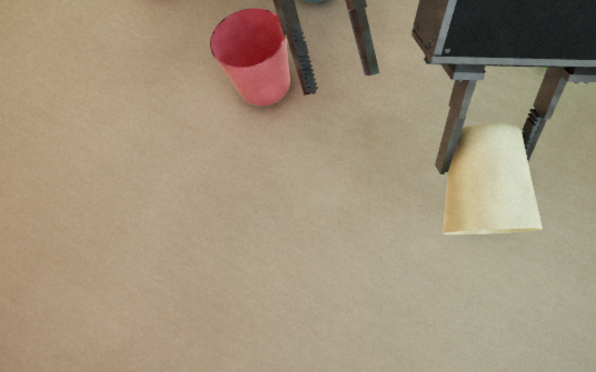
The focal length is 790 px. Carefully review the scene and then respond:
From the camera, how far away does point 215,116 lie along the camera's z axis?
85.1cm

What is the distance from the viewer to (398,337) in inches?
27.36

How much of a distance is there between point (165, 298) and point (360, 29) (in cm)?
31.4

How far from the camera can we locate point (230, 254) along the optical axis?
0.765 meters

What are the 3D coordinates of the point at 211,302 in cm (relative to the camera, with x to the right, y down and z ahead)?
(-8.1, 10.9, 74.4)

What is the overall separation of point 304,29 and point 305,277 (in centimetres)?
29.9

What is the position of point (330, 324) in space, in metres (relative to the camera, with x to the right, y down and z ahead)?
(0.029, 0.124, 0.712)

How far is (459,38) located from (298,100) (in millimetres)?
321

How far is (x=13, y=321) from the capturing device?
0.773 m

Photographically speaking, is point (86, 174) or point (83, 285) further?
point (86, 174)

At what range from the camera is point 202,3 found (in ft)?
3.069

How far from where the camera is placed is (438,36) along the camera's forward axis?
53.4cm

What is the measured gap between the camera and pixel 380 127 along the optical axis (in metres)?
0.805

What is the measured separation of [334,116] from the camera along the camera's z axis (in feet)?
2.698

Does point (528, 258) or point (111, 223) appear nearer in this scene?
point (528, 258)

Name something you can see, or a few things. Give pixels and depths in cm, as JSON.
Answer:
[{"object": "red plastic cup", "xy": [259, 56], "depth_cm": 85.5}, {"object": "yellow plastic cup", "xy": [493, 158], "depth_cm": 60.5}]

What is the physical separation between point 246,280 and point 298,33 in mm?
234

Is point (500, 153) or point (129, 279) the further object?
point (129, 279)
